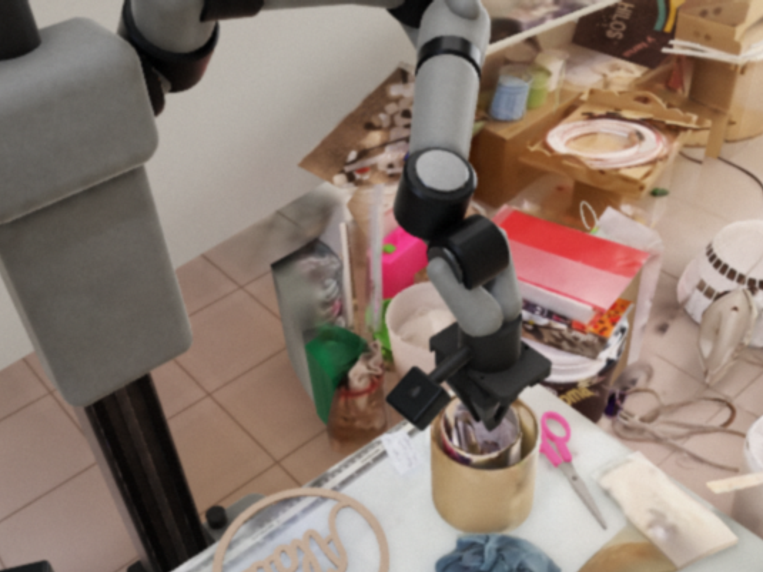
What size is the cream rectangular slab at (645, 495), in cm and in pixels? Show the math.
True size ≈ 13.7 cm
Opposite edges: (611, 463), (708, 555)
Size in the image = √((708 - 611)² + (555 - 463)²) = 134 px
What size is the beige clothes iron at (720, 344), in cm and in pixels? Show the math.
True size ≈ 24.9 cm
Opposite edges: (708, 386), (737, 289)
Size in the image = √((737 - 708)² + (386 - 289)²) = 101 px
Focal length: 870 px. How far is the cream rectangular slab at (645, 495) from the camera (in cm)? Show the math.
Depth = focal length × true size / size in the image = 870 × 13.7 / 134 = 88.9 cm
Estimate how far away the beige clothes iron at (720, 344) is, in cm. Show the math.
Depth = focal length × true size / size in the image = 870 × 24.9 / 101 = 214.5 cm
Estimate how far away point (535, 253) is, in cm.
192.3
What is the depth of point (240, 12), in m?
0.811
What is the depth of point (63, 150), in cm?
79.9
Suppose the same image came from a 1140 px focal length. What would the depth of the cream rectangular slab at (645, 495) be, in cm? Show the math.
Depth = focal length × true size / size in the image = 1140 × 13.7 / 134 = 116.6 cm
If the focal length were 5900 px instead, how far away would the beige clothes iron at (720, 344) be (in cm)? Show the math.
Depth = focal length × true size / size in the image = 5900 × 24.9 / 101 = 1454.6 cm
